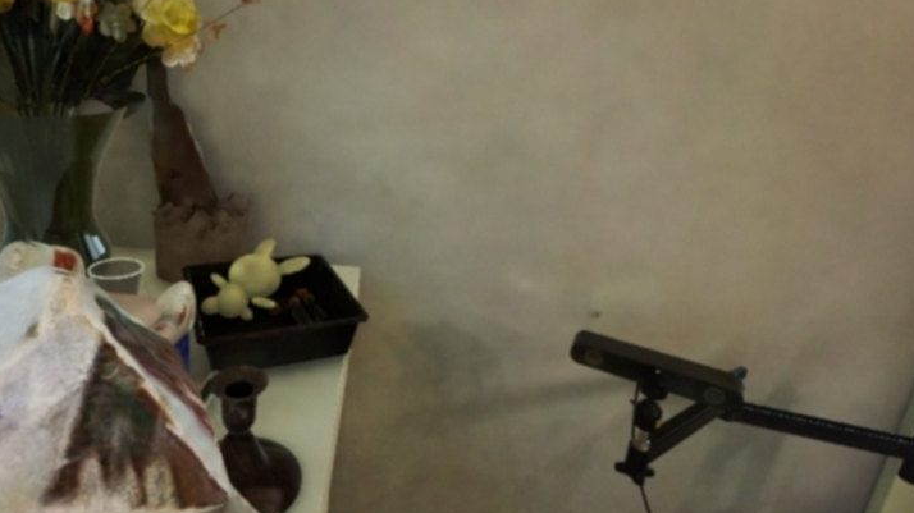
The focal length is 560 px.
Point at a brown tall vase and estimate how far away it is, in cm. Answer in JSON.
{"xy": [192, 206], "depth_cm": 72.6}
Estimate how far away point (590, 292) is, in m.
0.827
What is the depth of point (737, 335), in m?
0.841
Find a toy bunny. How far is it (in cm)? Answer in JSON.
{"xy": [237, 292], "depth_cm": 63.2}
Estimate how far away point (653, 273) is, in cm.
81.4
